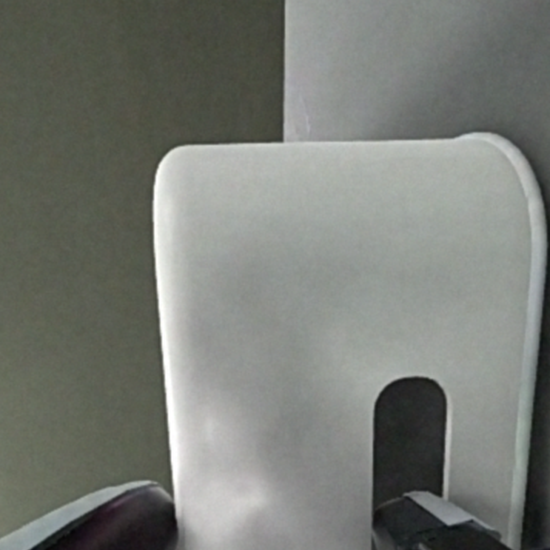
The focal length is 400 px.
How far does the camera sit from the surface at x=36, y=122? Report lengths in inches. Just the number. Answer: 36
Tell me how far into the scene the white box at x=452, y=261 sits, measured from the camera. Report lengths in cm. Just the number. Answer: 9
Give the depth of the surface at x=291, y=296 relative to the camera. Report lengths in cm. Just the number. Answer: 9
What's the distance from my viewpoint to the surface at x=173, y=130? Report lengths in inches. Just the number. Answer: 38
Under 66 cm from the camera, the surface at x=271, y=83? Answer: No.
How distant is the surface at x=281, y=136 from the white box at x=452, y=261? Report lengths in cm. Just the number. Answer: 95
